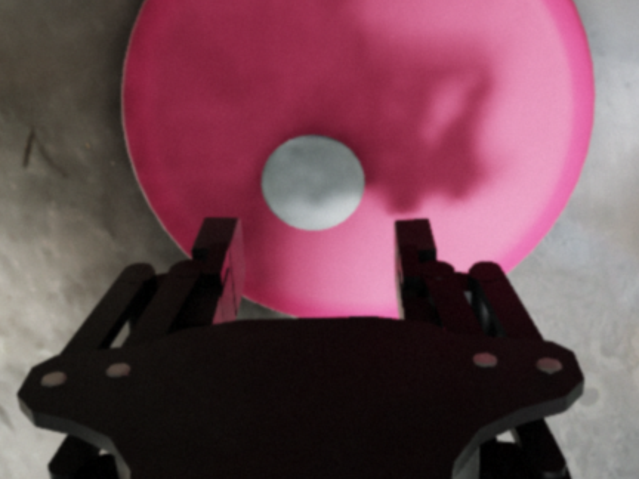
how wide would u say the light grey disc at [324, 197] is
1.1 in
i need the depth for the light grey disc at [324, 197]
9.2 in
